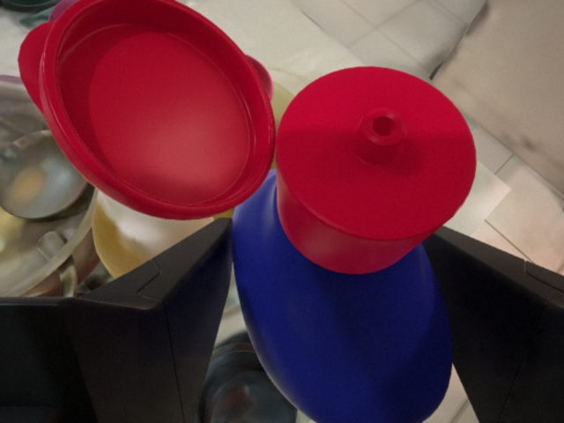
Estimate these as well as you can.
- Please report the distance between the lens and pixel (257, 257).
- approx. 8.2 centimetres
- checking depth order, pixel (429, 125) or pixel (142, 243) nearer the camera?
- pixel (429, 125)
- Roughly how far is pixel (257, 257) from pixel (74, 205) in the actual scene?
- approx. 30.0 centimetres
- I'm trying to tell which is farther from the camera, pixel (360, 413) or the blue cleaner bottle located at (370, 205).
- pixel (360, 413)
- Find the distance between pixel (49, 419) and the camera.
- approx. 4.1 centimetres
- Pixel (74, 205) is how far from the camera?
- approx. 32.3 centimetres
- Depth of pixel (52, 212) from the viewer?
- approx. 30.4 centimetres
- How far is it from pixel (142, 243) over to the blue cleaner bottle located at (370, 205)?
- approx. 17.2 centimetres
